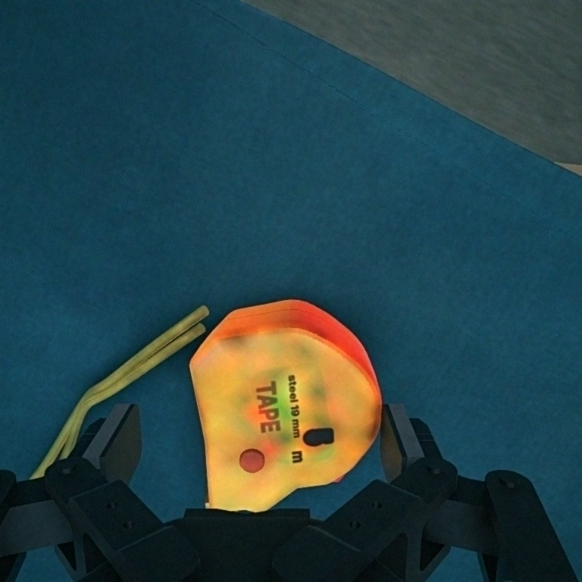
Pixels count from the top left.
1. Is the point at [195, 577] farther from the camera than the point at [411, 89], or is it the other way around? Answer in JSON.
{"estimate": "point at [411, 89]"}
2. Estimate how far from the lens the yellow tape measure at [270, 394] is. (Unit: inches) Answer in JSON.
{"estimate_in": 7.8}
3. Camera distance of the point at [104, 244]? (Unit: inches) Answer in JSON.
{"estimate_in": 8.7}
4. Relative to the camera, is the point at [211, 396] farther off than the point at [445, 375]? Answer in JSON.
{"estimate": false}
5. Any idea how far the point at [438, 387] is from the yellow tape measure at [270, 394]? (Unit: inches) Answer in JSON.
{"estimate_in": 3.1}
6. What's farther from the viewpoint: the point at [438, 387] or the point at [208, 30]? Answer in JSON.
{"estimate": "point at [438, 387]"}
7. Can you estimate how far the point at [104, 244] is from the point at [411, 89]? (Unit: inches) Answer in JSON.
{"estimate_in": 5.1}
